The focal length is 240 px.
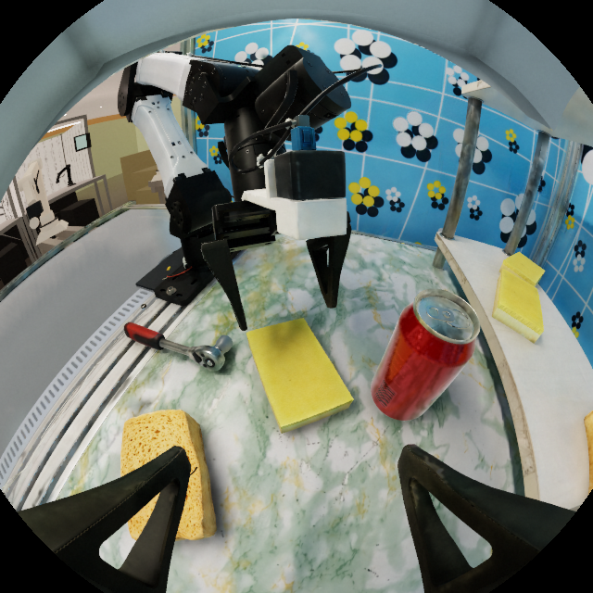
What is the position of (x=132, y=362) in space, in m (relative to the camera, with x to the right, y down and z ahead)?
(-0.195, 0.079, 0.238)

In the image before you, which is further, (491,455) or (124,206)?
(124,206)

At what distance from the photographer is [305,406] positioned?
193mm

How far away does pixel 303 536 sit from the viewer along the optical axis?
0.120 meters

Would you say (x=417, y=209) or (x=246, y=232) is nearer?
(x=246, y=232)

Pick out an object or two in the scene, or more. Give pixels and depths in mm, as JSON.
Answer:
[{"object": "yellow cleaning sponge", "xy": [518, 312], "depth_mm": 191}, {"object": "red soda can", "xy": [402, 371], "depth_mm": 160}, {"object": "ratchet wrench", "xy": [140, 335], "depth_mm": 247}]

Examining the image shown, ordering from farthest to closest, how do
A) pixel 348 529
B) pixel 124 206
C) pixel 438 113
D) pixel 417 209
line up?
pixel 124 206 > pixel 417 209 > pixel 438 113 > pixel 348 529

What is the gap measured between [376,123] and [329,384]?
0.531m

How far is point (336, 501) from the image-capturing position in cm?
14.3

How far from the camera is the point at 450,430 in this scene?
0.600ft

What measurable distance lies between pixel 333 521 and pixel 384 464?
66 mm

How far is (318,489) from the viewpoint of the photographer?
15.1cm

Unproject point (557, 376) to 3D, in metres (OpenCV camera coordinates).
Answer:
(0.279, 0.086, 0.141)

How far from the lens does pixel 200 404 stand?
0.208 m

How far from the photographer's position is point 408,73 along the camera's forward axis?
12.81 inches

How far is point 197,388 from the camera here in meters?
0.222

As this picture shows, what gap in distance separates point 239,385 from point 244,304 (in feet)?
0.414

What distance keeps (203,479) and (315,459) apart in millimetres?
93
